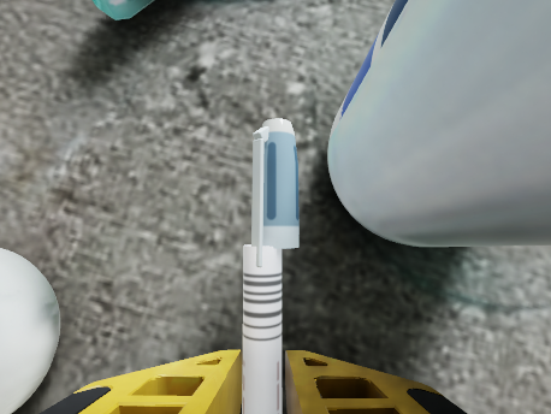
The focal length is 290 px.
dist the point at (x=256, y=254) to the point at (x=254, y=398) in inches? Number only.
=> 1.4
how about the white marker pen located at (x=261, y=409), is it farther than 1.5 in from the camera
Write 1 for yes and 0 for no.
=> 1
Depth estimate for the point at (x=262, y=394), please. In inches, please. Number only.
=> 2.9
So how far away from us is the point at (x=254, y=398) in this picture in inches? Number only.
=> 2.9
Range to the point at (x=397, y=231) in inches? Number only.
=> 3.8
